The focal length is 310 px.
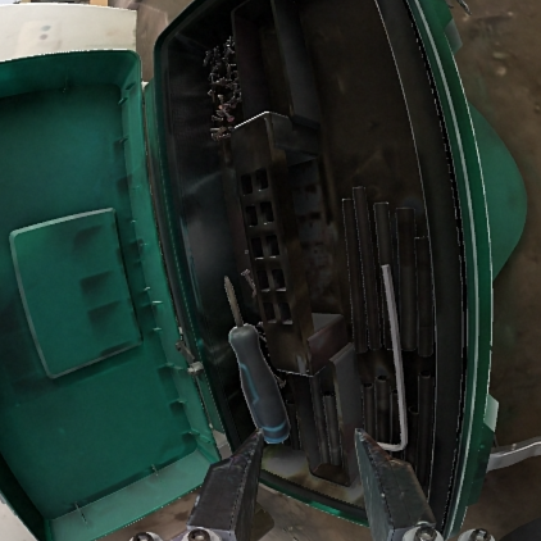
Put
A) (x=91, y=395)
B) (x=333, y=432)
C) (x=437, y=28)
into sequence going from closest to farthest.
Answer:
(x=437, y=28)
(x=333, y=432)
(x=91, y=395)

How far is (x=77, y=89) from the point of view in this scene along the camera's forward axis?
241 millimetres

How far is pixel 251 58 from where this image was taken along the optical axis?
0.203 m

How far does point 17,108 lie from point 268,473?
1.423 ft

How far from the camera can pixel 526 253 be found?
200mm

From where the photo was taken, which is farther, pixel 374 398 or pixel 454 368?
pixel 374 398

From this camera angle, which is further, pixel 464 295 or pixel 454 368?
pixel 464 295

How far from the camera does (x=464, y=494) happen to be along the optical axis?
0.441ft

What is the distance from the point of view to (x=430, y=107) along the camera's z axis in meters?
0.114

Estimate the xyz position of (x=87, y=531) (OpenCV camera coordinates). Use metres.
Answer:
(-0.196, 0.250, 0.195)

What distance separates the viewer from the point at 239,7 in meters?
0.184

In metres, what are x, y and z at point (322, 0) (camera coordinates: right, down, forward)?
(0.031, -0.205, 0.171)

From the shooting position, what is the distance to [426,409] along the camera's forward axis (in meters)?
0.173

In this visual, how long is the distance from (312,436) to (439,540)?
20.7cm

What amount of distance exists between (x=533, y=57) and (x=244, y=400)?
16.23 inches

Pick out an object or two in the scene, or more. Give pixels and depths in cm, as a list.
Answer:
- large hex key (387, 282): 16.9 cm
- green toolbox (78, 295): 24.4 cm
- short blue-grey screwdriver (262, 389): 24.3 cm

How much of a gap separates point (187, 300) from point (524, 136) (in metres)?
0.320

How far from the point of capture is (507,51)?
0.541ft
